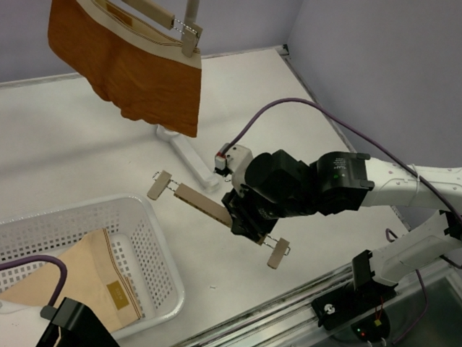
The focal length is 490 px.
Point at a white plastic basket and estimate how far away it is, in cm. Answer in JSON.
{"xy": [128, 202], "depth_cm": 95.4}
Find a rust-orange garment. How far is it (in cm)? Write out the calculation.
Pixel: (148, 88)
Opposite edges: (48, 23), (199, 103)
Size in the image = sqrt((199 - 48)^2 + (103 - 23)^2) = 171 px
Actual size ≈ 34.2 cm
Distance = focal length * actual size / size in the image = 490 * 34.2 / 171 = 98.0 cm
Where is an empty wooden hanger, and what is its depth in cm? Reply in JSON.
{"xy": [191, 198], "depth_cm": 90.4}
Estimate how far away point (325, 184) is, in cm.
70.3
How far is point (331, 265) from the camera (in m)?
1.11
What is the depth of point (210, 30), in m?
1.37
